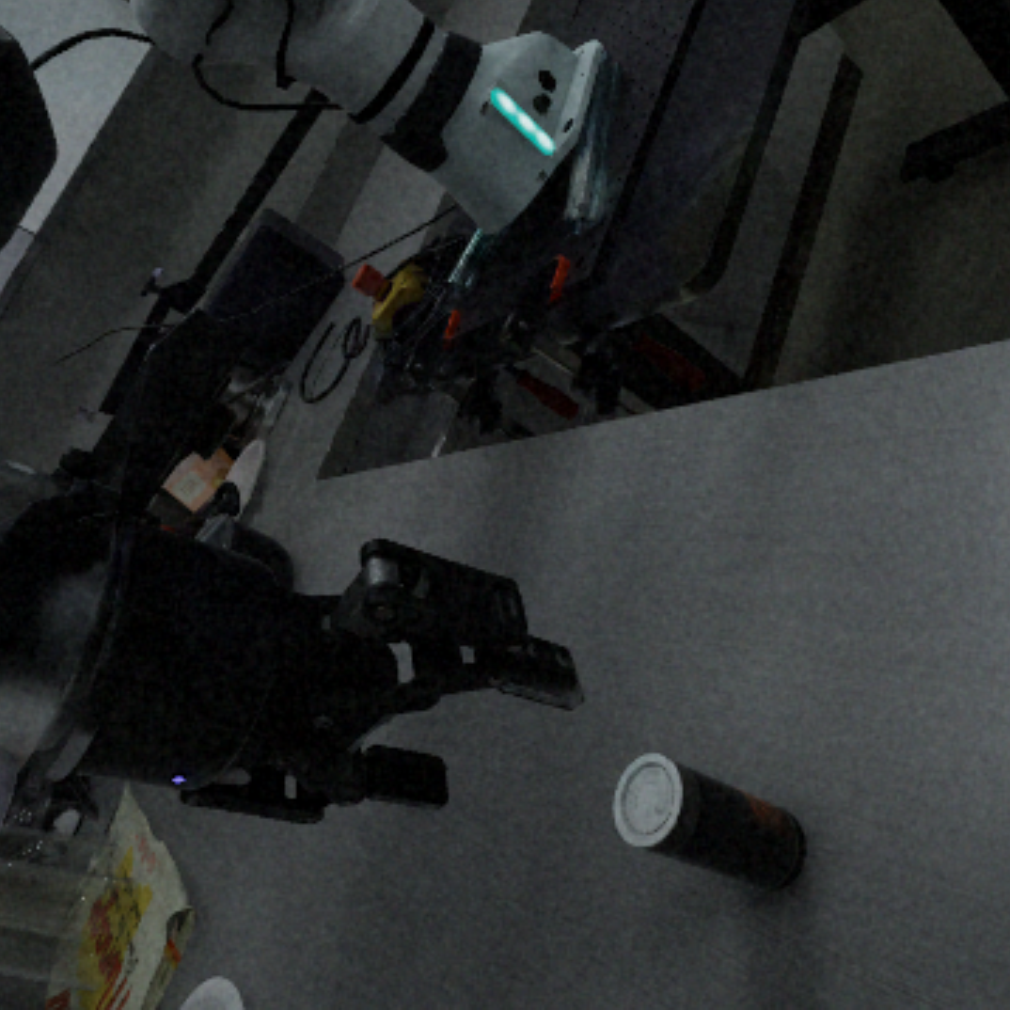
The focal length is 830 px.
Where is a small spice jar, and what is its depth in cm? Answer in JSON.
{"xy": [720, 847], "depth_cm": 36.6}
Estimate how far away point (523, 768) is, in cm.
58.8
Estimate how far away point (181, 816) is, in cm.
107.6
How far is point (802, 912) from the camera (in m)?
0.386
